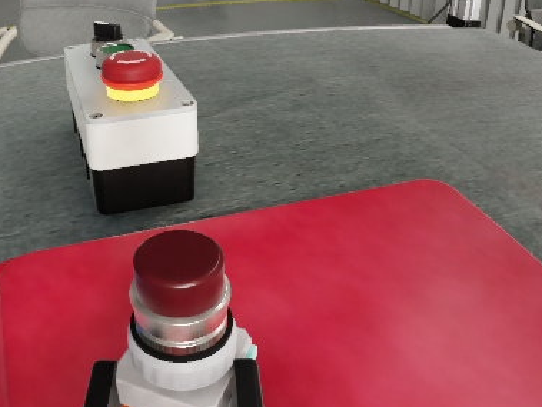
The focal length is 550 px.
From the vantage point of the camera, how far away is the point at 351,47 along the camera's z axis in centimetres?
68.4

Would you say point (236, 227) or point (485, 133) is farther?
point (485, 133)

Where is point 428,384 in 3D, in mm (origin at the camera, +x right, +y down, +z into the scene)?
(64, 71, 207)

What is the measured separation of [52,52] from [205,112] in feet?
2.413

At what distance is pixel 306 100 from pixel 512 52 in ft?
1.422

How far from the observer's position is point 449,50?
2.370 ft

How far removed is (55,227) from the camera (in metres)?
0.323

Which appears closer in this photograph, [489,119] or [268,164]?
[268,164]

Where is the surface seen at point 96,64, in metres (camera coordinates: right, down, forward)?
(-0.123, -0.100, 0.374)

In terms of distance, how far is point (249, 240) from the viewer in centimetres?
27.9

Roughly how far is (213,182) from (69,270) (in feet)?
0.498

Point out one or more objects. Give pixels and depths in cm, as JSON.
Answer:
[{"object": "switch", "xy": [176, 276], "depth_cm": 11.8}, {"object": "control box", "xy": [145, 146], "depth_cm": 32.0}]

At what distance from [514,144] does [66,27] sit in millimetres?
930

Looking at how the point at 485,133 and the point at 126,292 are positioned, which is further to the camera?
the point at 485,133

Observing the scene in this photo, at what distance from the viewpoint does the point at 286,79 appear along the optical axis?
1.855 feet

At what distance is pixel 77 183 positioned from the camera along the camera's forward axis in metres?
0.368

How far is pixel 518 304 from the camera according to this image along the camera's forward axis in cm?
25.1

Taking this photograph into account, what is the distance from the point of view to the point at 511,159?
45.1 centimetres
